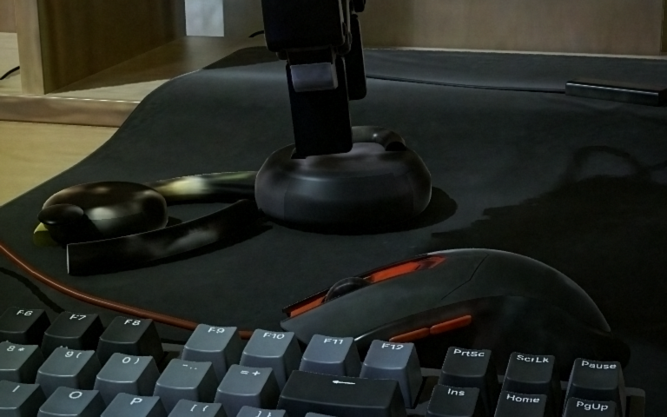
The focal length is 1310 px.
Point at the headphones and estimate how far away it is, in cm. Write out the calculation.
Location: (333, 182)
Endpoints: (37, 227), (427, 168)
Apparent span = √((427 − 37)² + (227 − 168)²) = 394 px
Actual span ≈ 19.0 cm
Depth = focal length × actual span ÷ apparent span = 1310 × 19.0 ÷ 394 = 63.2 cm
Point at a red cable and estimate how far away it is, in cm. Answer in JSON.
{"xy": [110, 305], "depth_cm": 50.4}
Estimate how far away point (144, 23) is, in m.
1.016
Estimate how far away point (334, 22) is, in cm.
45.5
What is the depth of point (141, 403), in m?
0.377
